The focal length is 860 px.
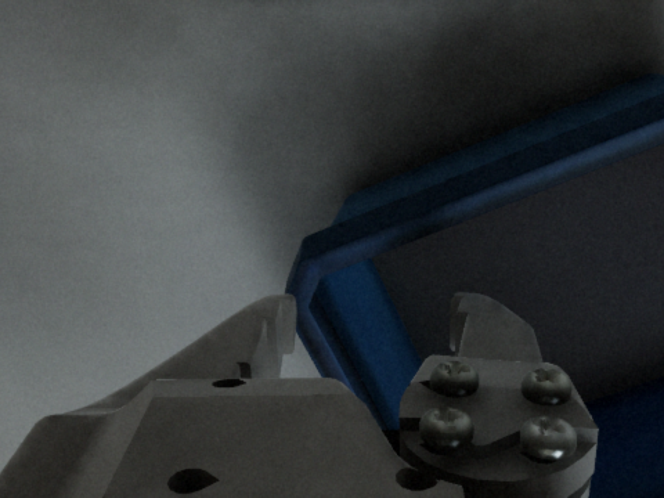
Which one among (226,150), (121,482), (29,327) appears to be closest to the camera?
(121,482)

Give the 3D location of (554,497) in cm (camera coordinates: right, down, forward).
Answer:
(2.2, 2.4, 8.3)

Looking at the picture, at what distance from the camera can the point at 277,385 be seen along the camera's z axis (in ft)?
0.325

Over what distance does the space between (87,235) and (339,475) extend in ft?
0.599

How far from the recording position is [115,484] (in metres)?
0.080

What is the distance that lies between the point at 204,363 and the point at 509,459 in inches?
2.48

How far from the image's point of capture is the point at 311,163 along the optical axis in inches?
9.23

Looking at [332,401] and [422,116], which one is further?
[422,116]

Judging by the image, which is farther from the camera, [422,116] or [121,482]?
[422,116]

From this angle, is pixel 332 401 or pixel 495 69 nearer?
pixel 332 401

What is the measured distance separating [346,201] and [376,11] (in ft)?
0.163

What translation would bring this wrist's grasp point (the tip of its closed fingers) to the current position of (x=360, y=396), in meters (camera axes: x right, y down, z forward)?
(-0.002, 0.023, 0.029)

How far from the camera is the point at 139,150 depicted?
0.235 metres

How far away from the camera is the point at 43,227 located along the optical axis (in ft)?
0.810

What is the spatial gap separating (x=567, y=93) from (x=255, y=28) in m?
0.082

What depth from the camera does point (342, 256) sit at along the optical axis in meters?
0.185

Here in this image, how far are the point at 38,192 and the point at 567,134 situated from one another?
14.5cm

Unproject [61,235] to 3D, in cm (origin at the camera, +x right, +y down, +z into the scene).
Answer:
(-7.6, -0.4, 24.8)

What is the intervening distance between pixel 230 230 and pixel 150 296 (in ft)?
0.108

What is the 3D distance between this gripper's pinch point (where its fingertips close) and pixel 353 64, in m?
0.076

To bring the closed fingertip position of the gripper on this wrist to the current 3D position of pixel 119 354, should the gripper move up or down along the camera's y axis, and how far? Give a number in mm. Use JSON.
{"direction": "down", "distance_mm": 21}

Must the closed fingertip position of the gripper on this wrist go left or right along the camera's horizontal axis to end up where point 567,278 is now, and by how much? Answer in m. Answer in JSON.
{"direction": "right", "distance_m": 0.058}

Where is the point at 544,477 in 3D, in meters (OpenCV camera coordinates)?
(0.020, 0.022, 0.081)

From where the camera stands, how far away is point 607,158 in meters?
0.172

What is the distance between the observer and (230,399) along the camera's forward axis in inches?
3.71

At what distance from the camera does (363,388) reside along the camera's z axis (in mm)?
208

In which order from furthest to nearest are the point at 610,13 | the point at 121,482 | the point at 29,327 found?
the point at 29,327, the point at 610,13, the point at 121,482
